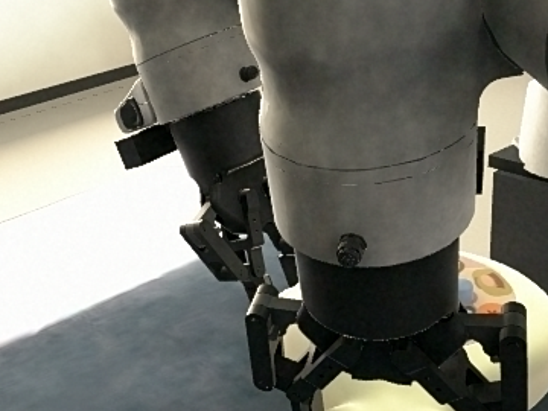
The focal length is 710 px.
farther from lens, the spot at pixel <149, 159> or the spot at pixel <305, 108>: spot at pixel <149, 159>
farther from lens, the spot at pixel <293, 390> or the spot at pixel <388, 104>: spot at pixel <293, 390>
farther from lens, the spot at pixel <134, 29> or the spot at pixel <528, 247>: spot at pixel <528, 247>
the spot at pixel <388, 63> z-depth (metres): 0.241
